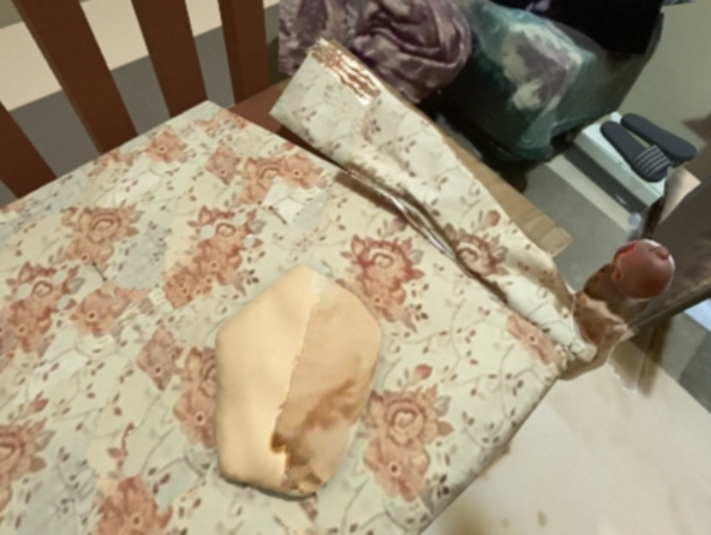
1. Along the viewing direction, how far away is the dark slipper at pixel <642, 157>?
The dark slipper at pixel <642, 157> lies at roughly 113.0 cm from the camera.
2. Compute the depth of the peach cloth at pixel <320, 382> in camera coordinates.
The distance from the camera to the peach cloth at pixel <320, 382> is 43.9 cm.
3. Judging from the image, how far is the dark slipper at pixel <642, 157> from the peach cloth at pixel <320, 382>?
Going straight from the dark slipper at pixel <642, 157> to the peach cloth at pixel <320, 382> covers 112.6 cm.
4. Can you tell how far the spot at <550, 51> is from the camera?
The scene depth at the spot at <550, 51> is 97.2 cm.
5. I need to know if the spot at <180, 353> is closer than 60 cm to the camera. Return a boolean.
True
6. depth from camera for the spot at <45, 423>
From where the picture was taken, the spot at <45, 423> is about 44.4 cm away.
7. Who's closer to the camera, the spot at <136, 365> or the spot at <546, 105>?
Between the spot at <136, 365> and the spot at <546, 105>, the one that comes first in depth is the spot at <136, 365>.
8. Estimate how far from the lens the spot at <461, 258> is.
The distance between the camera and the spot at <461, 258> comes out to 54.7 cm.
